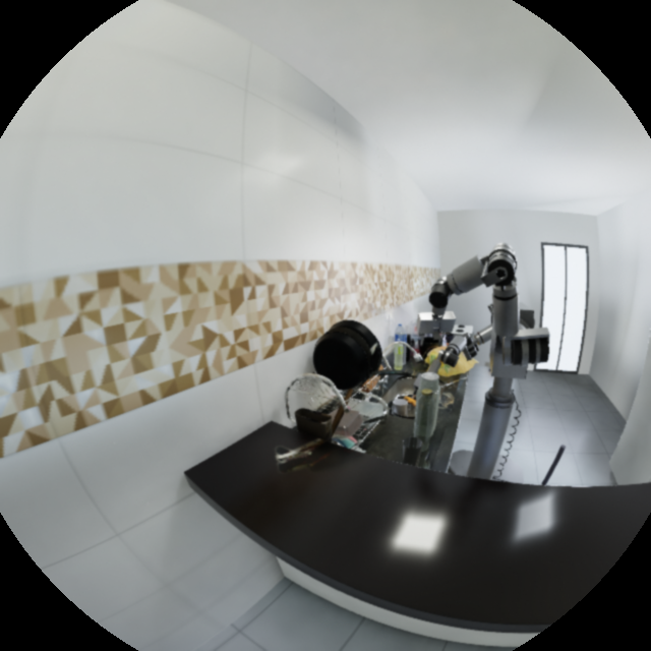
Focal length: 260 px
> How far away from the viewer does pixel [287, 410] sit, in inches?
36.0 inches
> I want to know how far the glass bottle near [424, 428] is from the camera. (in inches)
34.6 inches
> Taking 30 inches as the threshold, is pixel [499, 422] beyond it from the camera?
yes
